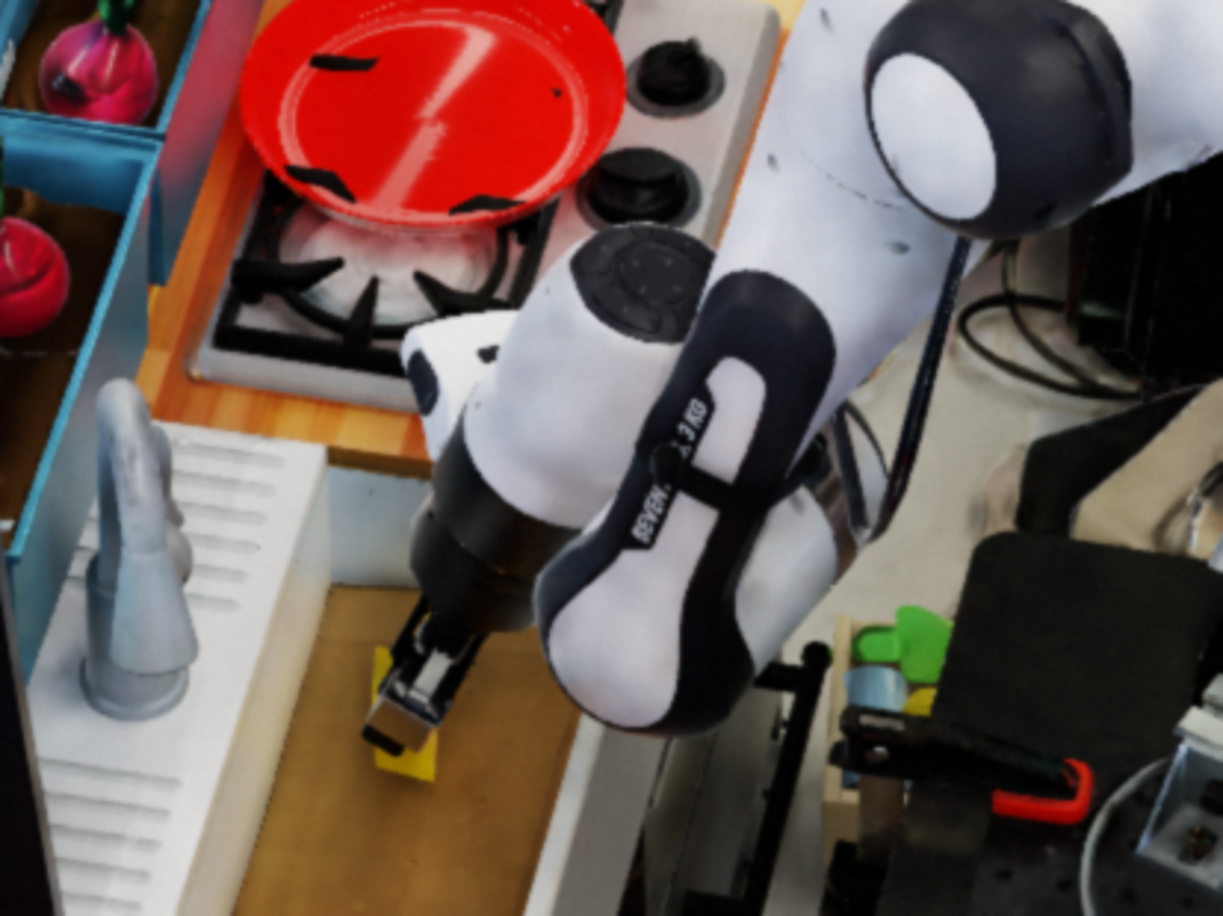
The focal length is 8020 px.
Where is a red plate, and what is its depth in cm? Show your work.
Location: (471, 134)
Opposite edges: (240, 96), (625, 96)
Apparent size = 625 - 240 = 385 px
Actual size ~ 18.3 cm
Depth = focal length * actual size / apparent size = 8020 * 18.3 / 385 = 381.2 cm
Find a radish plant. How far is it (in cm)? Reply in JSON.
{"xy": [110, 60], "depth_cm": 366.1}
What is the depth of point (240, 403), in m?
3.734
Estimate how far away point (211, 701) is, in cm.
360.6
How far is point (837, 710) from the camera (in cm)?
414.1
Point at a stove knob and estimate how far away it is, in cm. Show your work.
Location: (621, 196)
Opposite edges: (584, 186), (690, 186)
Apparent size = 690 - 584 = 106 px
Actual size ~ 5.0 cm
Depth = focal length * actual size / apparent size = 8020 * 5.0 / 106 = 378.3 cm
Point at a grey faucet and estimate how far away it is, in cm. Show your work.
Location: (146, 648)
Opposite edges: (100, 393), (160, 676)
Apparent size = sqrt((160 - 100)**2 + (676 - 393)**2) = 289 px
Actual size ~ 12.5 cm
Depth = focal length * actual size / apparent size = 8020 * 12.5 / 289 = 346.9 cm
